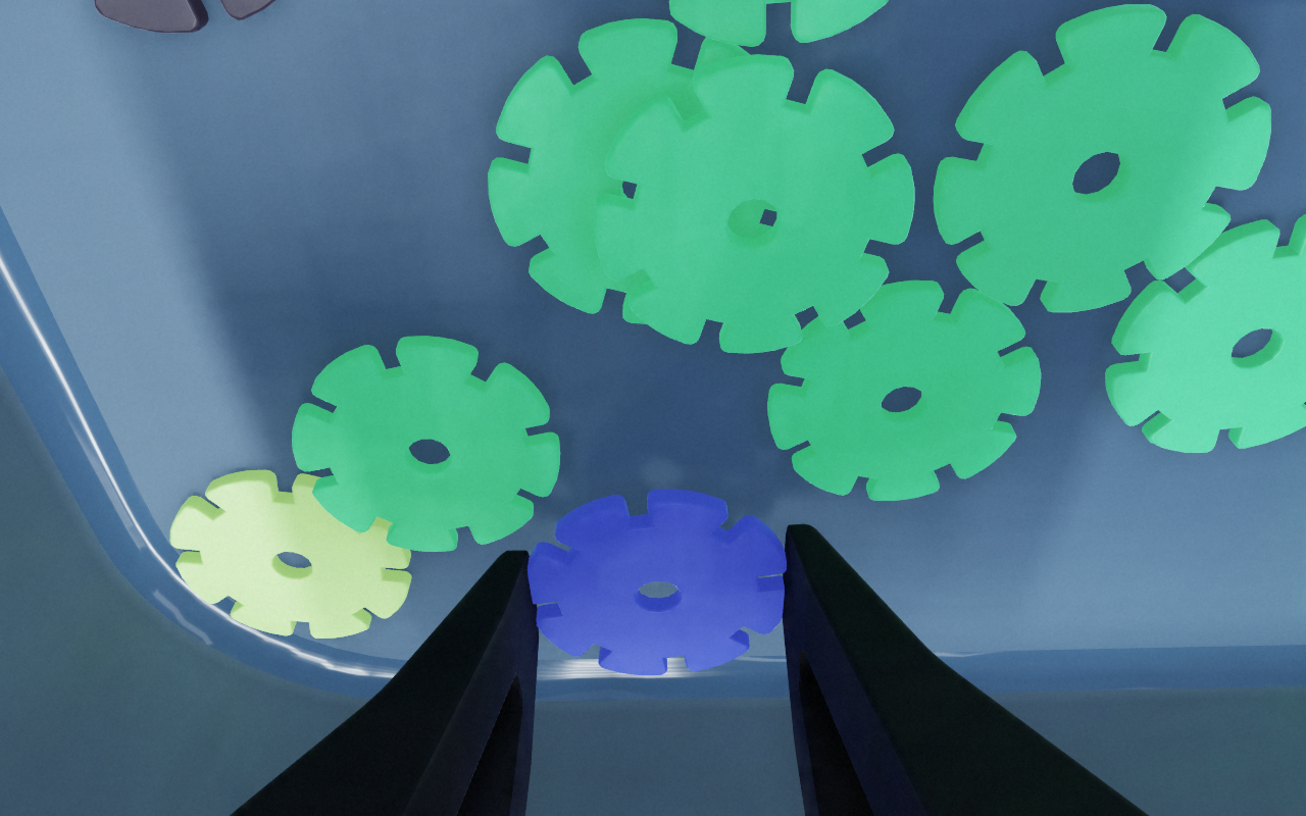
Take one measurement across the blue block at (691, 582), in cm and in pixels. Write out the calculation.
True span ≈ 3.1 cm
Endpoints: (528, 582), (783, 582)
Span in pixels = 783 − 528 = 255 px
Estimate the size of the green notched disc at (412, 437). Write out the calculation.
True span ≈ 2.8 cm
Endpoints: (312, 387), (518, 490)
Span in pixels = √((518 − 312)² + (490 − 387)²) = 230 px
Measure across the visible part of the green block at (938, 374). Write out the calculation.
True span ≈ 3.2 cm
Endpoints: (784, 449), (1025, 333)
Span in pixels = √((1025 − 784)² + (449 − 333)²) = 267 px
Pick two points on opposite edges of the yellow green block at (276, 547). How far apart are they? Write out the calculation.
True span ≈ 3.2 cm
Endpoints: (192, 495), (387, 617)
Span in pixels = √((387 − 192)² + (617 − 495)²) = 230 px
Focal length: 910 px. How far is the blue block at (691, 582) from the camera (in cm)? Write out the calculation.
Depth = focal length × true span ÷ span in pixels = 910 × 3.1 ÷ 255 = 11.1 cm
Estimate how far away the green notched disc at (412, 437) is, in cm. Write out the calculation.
Depth = focal length × true span ÷ span in pixels = 910 × 2.8 ÷ 230 = 11.1 cm
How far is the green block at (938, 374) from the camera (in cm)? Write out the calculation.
Depth = focal length × true span ÷ span in pixels = 910 × 3.2 ÷ 267 = 10.9 cm
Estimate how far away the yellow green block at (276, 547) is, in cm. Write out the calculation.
Depth = focal length × true span ÷ span in pixels = 910 × 3.2 ÷ 230 = 12.7 cm
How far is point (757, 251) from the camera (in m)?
0.096
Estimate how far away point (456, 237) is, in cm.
10.0
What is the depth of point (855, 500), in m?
0.125
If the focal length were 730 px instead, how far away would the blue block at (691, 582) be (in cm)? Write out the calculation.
Depth = focal length × true span ÷ span in pixels = 730 × 3.1 ÷ 255 = 8.9 cm
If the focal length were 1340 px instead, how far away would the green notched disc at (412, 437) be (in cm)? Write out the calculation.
Depth = focal length × true span ÷ span in pixels = 1340 × 2.8 ÷ 230 = 16.3 cm
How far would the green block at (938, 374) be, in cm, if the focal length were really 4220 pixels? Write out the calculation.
Depth = focal length × true span ÷ span in pixels = 4220 × 3.2 ÷ 267 = 50.6 cm
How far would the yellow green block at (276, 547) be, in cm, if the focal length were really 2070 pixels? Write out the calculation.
Depth = focal length × true span ÷ span in pixels = 2070 × 3.2 ÷ 230 = 28.8 cm
